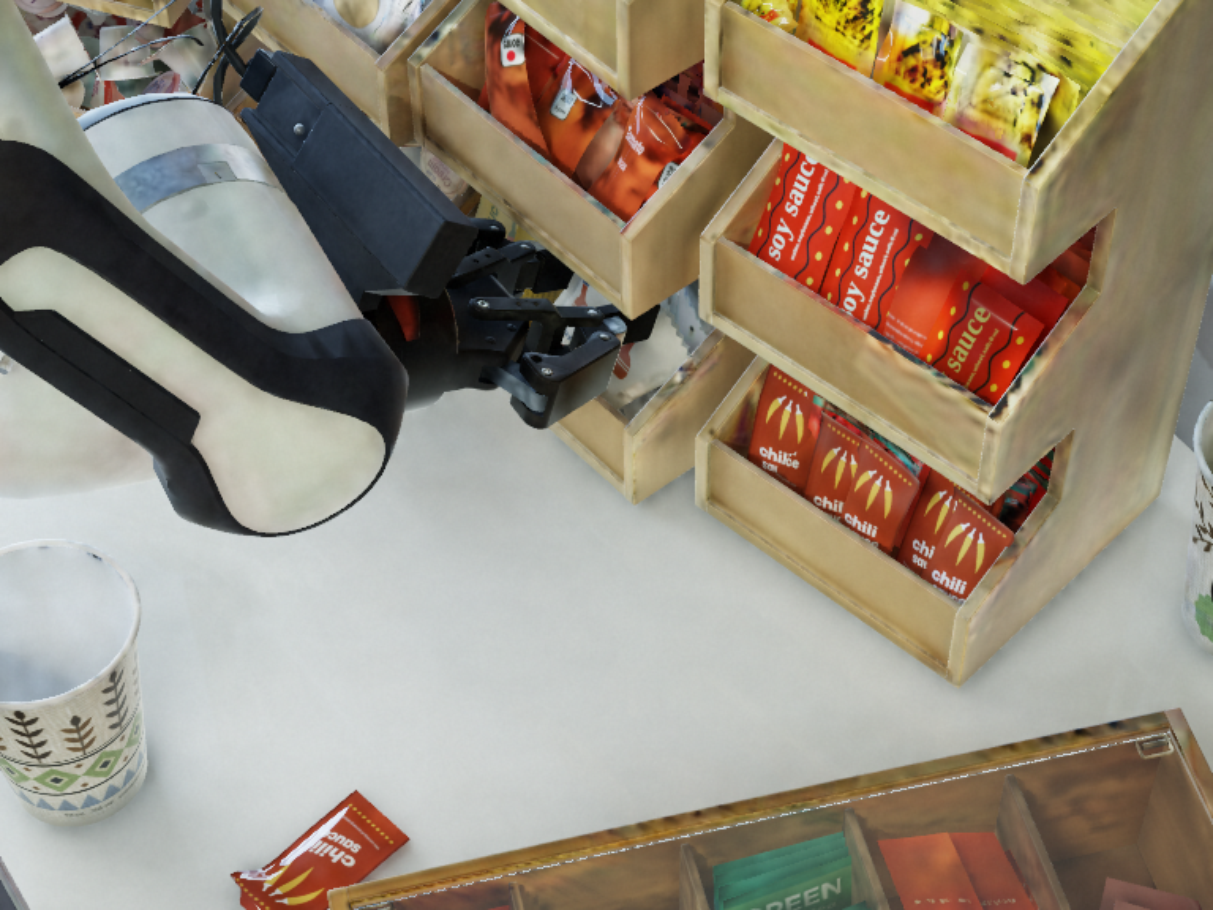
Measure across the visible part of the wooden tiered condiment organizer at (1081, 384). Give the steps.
Physical span ≈ 20.8 cm
Opposite edges: (742, 344), (1195, 344)
Span in the image = 1195 - 742 = 453 px
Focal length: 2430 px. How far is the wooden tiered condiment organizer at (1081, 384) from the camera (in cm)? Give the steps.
Distance = focal length * physical span / span in the image = 2430 * 20.8 / 453 = 111.6 cm
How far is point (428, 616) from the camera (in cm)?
115.6
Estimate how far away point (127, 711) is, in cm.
104.0
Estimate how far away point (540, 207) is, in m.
1.120
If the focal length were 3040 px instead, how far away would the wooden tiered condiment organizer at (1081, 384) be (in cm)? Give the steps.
Distance = focal length * physical span / span in the image = 3040 * 20.8 / 453 = 139.6 cm
